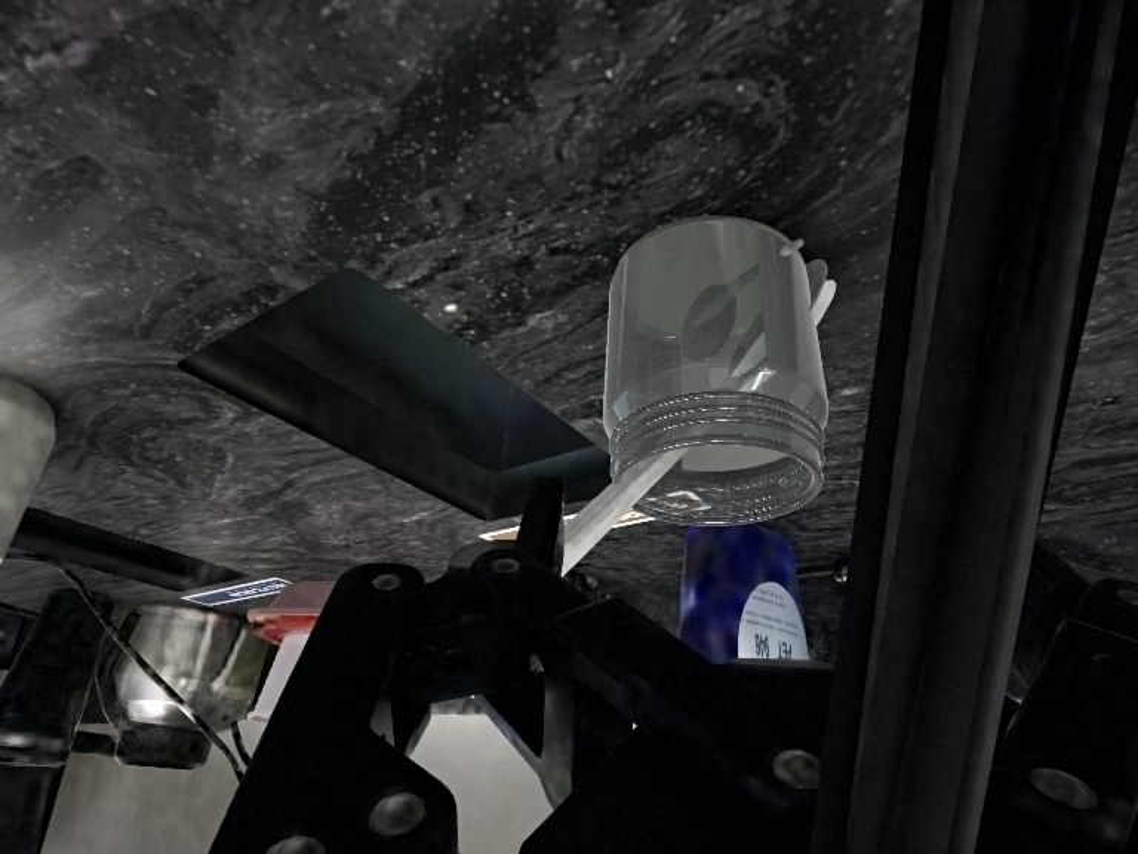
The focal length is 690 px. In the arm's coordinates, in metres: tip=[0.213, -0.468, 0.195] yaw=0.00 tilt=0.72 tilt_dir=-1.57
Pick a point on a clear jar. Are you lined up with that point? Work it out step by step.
Clear jar: at (723, 358)
Going straight down, the gripper lands at: (721, 180)
Offset right in the image ≈ -0.001 m
Offset up in the image ≈ -0.008 m
Image right, in the arm's axes = (cos(yaw), sin(yaw)) = (cos(0.00), sin(0.00)) = (1.000, 0.000)
Image up, in the arm's axes = (-sin(yaw), cos(yaw)) = (0.000, 1.000)
Move = offset right × image right + offset up × image up = -0.001 × (1.000, 0.000) + (-0.008) × (0.000, 1.000) = (-0.001, -0.008) m
Target = tip + move = (0.213, -0.468) + (-0.001, -0.008) = (0.212, -0.476) m
Length of the move = √((-0.001)² + (-0.008)²) = 0.008 m
Lined up (within 0.02 m)? 0.008 < 0.02, so yes
